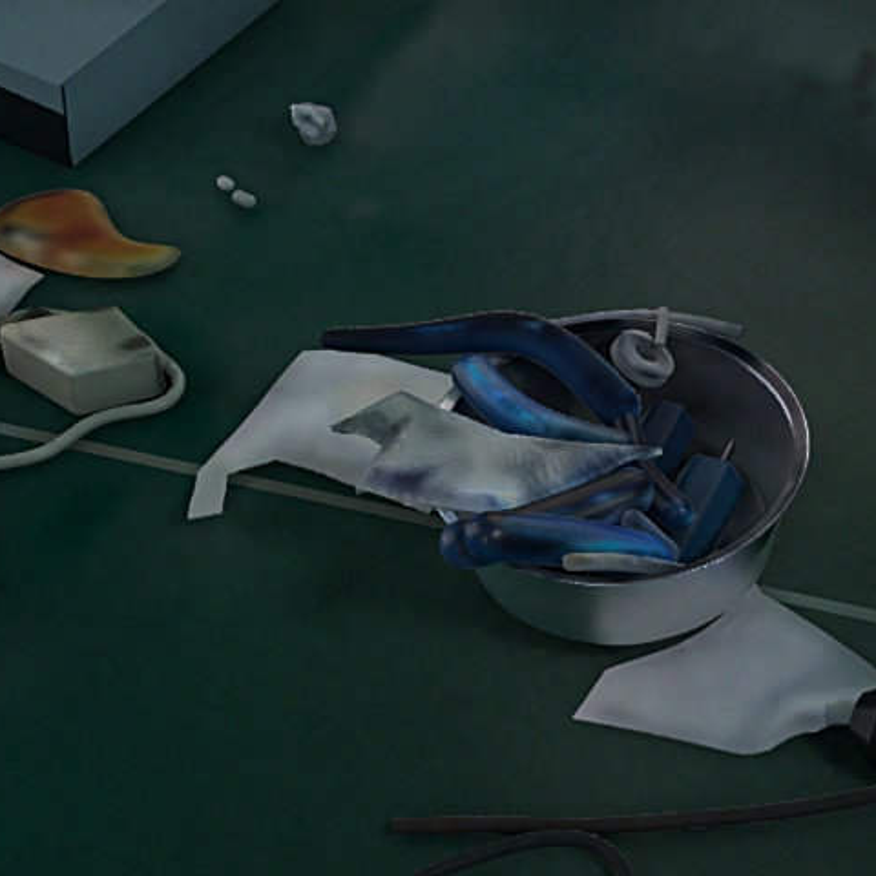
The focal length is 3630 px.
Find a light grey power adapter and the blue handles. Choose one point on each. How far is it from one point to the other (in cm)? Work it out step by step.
Light grey power adapter: pixel (97, 358), depth ~ 144.7 cm
Blue handles: pixel (451, 340), depth ~ 135.5 cm
Gap across the image ~ 13.7 cm
Depth gap = 144.7 - 135.5 = 9.2 cm
Straight-line distance = sqrt(gap across the image**2 + depth gap**2) = sqrt(13.7**2 + 9.2**2) = 16.5 cm
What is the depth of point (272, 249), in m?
1.522
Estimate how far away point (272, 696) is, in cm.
133.6
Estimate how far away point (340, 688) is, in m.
1.335
